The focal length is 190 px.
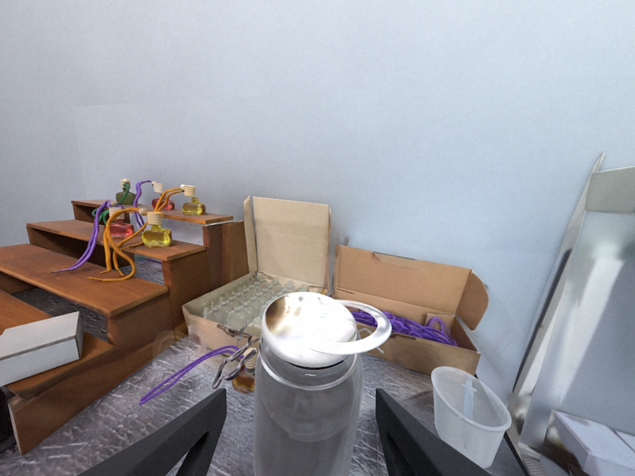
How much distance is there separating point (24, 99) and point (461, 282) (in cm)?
152.7

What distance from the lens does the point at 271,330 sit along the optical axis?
160 millimetres

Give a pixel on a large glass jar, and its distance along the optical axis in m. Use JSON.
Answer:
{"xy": [288, 426], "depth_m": 0.148}

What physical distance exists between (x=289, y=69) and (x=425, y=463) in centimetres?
58.2

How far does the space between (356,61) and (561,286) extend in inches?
21.90

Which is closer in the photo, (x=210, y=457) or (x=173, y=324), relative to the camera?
(x=210, y=457)

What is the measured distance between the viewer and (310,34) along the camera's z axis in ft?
1.327

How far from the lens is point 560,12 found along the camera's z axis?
299 millimetres

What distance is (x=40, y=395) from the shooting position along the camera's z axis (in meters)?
0.204

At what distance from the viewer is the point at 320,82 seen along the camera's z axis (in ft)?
1.363

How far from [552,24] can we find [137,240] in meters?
0.804

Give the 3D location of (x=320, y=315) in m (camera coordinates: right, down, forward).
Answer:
(0.003, 0.074, 0.185)

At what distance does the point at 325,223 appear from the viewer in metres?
0.426

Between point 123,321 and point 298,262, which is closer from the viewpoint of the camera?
point 123,321

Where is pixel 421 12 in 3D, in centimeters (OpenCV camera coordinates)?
(18.7, -40.3, 34.7)

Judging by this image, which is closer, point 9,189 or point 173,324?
point 173,324

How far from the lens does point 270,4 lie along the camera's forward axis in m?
0.417

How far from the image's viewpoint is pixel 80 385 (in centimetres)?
23.3
